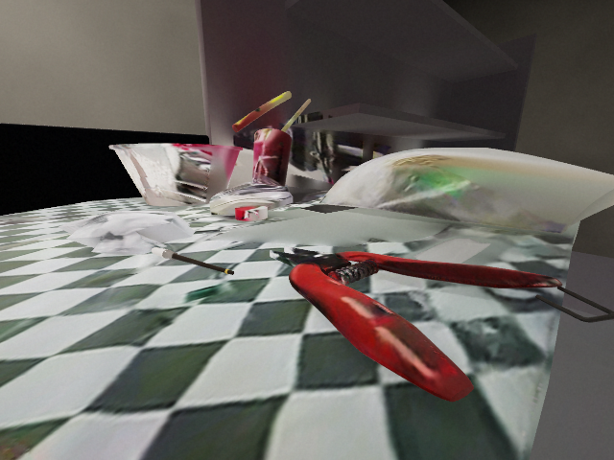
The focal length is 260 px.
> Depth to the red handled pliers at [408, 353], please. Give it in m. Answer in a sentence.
The distance between the lens and the red handled pliers at [408, 353] is 0.090 m.
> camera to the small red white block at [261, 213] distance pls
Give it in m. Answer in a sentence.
From the lens, the small red white block at [261, 213] is about 0.353 m away.
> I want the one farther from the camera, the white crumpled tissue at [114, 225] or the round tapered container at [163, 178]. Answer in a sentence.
In this photo, of the white crumpled tissue at [114, 225] and the round tapered container at [163, 178], the more distant one is the round tapered container.
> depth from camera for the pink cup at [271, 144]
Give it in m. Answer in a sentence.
In this image, the depth of the pink cup at [271, 144] is roughly 0.541 m.
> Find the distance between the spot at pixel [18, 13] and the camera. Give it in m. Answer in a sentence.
The camera sees the spot at pixel [18, 13] at a depth of 1.017 m.
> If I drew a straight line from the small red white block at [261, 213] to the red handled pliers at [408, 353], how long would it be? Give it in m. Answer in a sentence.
The direct distance between the small red white block at [261, 213] and the red handled pliers at [408, 353] works out to 0.287 m.
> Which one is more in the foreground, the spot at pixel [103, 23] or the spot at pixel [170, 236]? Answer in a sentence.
Comparing the spot at pixel [103, 23] and the spot at pixel [170, 236], the smaller distance from the camera belongs to the spot at pixel [170, 236].
